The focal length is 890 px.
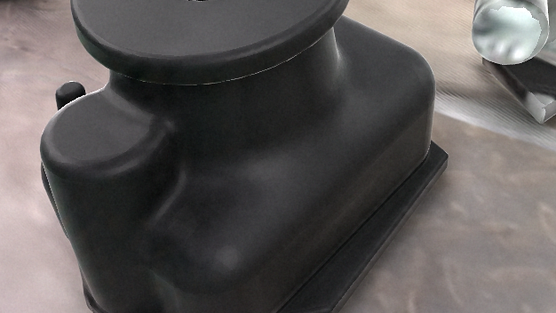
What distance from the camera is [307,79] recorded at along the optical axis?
1.064ft

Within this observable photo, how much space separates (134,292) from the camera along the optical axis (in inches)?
13.78

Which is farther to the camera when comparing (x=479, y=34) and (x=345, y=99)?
(x=479, y=34)

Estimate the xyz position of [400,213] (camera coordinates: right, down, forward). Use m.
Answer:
(0.054, 0.026, 0.394)

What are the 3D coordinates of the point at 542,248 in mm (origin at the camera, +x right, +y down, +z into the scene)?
(118, 41, 392)

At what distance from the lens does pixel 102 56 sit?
0.298 meters

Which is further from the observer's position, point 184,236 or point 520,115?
point 520,115

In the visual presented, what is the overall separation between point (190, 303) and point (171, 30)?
104mm

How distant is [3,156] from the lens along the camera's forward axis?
1.496ft

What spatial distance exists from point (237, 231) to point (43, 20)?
0.259 m

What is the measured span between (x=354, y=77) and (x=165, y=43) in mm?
100

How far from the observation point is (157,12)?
30.1 centimetres

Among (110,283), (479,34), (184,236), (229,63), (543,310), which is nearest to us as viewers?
(229,63)

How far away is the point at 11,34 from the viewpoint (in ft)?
1.704

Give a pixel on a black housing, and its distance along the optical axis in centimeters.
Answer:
[196,21], 29.6 centimeters

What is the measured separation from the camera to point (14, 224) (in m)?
0.426

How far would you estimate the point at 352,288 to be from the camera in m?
0.376

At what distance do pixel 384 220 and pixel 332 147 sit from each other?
62 millimetres
